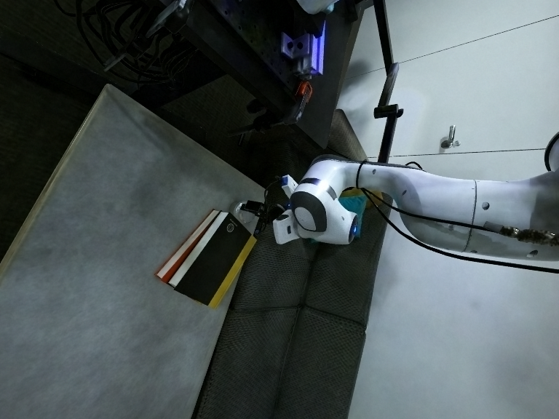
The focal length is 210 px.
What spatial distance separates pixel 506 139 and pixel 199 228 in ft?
5.468

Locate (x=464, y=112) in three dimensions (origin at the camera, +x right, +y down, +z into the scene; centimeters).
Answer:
(118.7, -62.5, 132.3)

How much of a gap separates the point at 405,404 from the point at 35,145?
6.094 ft

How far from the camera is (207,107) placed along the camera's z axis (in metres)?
1.072

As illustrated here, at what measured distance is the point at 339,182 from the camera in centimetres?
45.5

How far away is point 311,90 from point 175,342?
0.766 metres

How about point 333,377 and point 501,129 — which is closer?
point 333,377

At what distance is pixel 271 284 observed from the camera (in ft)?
3.326

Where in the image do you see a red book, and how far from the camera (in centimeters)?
(180,253), 56.8 centimeters

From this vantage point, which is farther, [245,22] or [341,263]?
[341,263]

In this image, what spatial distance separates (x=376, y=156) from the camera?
5.129 feet

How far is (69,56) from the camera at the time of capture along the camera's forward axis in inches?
26.89

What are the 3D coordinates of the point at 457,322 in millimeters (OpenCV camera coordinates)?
(879, 559, 1016)

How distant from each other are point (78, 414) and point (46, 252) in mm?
376

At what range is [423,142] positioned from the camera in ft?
4.600

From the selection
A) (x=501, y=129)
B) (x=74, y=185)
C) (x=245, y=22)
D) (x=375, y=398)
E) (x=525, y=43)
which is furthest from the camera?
(x=525, y=43)

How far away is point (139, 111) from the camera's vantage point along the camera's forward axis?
478 millimetres

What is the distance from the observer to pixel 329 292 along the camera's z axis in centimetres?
115.6

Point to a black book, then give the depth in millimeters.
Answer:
[226,244], 604 millimeters
